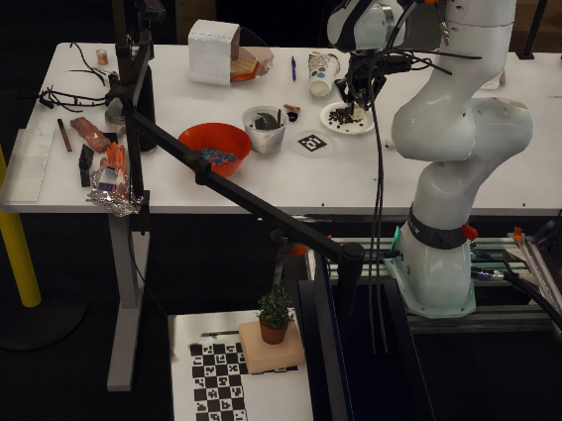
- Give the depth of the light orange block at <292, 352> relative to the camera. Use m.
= 1.21
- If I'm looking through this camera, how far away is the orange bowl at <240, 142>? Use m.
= 1.68
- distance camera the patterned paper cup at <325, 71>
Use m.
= 1.91
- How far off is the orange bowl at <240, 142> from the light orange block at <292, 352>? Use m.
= 0.63
